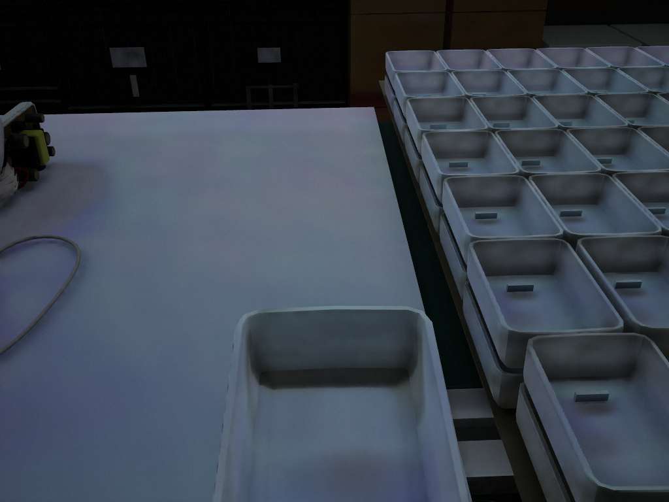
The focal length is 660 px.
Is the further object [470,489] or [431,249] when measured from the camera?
[431,249]

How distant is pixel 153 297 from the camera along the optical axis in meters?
0.283

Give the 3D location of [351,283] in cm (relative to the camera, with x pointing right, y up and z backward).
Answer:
(0.8, -1.4, -29.1)

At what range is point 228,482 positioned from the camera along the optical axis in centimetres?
10.5

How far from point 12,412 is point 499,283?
0.598 ft

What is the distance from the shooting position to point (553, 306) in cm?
24.3

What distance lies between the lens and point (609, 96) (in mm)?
412

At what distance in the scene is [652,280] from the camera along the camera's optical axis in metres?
0.257

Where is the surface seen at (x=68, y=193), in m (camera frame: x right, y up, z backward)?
(-0.152, 0.033, -0.374)

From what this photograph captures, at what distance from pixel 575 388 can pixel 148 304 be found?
6.78 inches

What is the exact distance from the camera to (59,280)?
29.5cm

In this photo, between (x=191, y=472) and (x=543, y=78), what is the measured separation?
37.9cm

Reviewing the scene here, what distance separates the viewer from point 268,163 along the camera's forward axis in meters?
0.410

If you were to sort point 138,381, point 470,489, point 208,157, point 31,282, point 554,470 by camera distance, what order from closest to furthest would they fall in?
1. point 554,470
2. point 470,489
3. point 138,381
4. point 31,282
5. point 208,157

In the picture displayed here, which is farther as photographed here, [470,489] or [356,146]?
[356,146]

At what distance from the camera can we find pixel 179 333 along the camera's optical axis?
26.1 centimetres

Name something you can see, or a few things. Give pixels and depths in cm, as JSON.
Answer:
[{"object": "open rectangular container", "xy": [394, 66], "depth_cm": 51.7}]

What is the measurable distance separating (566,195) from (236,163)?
200mm
